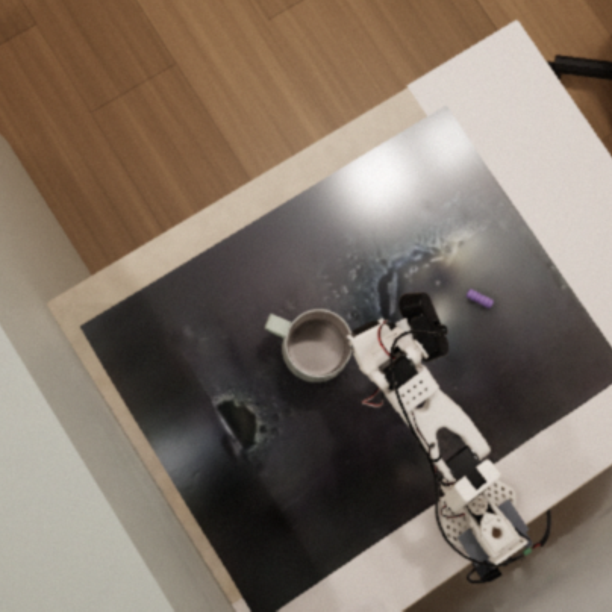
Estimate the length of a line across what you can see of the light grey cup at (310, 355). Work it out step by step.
Actual size ≈ 9.0 cm
Edges: (306, 312), (313, 381)
Size in pixels = √((313 - 306)² + (381 - 312)²) = 69 px
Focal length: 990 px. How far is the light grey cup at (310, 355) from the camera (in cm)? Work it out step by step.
Depth = focal length · actual size / size in pixels = 990 · 9.0 / 69 = 129.1 cm
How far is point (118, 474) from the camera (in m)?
1.13
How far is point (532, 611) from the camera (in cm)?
127.9
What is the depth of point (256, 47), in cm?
219.9
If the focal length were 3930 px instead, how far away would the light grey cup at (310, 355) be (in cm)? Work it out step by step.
Depth = focal length · actual size / size in pixels = 3930 · 9.0 / 69 = 512.6 cm
